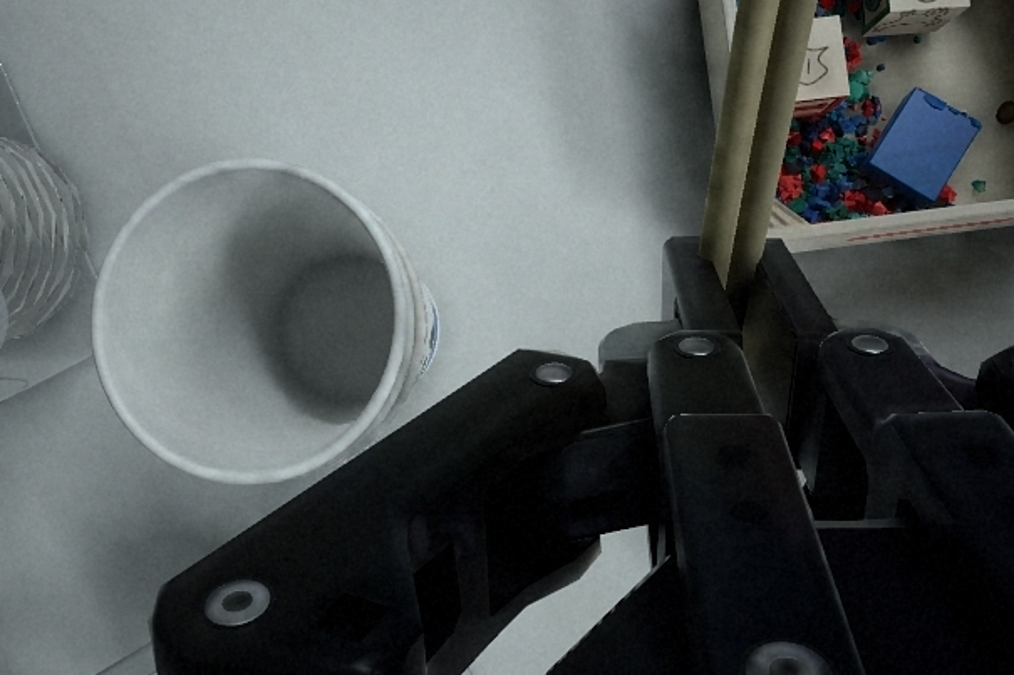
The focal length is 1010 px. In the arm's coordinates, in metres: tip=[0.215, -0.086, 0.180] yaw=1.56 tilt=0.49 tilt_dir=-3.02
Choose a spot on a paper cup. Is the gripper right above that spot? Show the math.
Paper cup: pixel (257, 342)
Where the gripper would land: (658, 323)
Offset right in the picture ~ -0.147 m
Offset up in the picture ~ -0.006 m
Picture right, in the arm's axes = (cos(yaw), sin(yaw)) = (cos(1.56), sin(1.56)) = (0.011, 1.000)
Picture up, in the arm's axes = (-sin(yaw), cos(yaw)) = (-1.000, 0.011)
Move = offset right * picture right + offset up * picture up = -0.147 * (0.011, 1.000) + (-0.006) * (-1.000, 0.011) = (0.004, -0.147) m
New position = tip + move = (0.215, -0.086) + (0.004, -0.147) = (0.219, -0.233) m
Length of the move = sqrt(0.004**2 + (-0.147)**2) = 0.147 m
Lined up (within 0.02 m)? 0.147 >= 0.02, so no
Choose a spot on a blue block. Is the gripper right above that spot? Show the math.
Blue block: pixel (920, 138)
Where the gripper would land: (658, 323)
Offset right in the picture ~ 0.100 m
Offset up in the picture ~ 0.068 m
Picture right, in the arm's axes = (cos(yaw), sin(yaw)) = (cos(1.56), sin(1.56)) = (0.011, 1.000)
Picture up, in the arm's axes = (-sin(yaw), cos(yaw)) = (-1.000, 0.011)
Move = offset right * picture right + offset up * picture up = 0.100 * (0.011, 1.000) + 0.068 * (-1.000, 0.011) = (-0.067, 0.101) m
New position = tip + move = (0.215, -0.086) + (-0.067, 0.101) = (0.148, 0.015) m
Length of the move = sqrt((-0.067)**2 + 0.101**2) = 0.121 m
Lined up (within 0.02 m)? 0.121 >= 0.02, so no
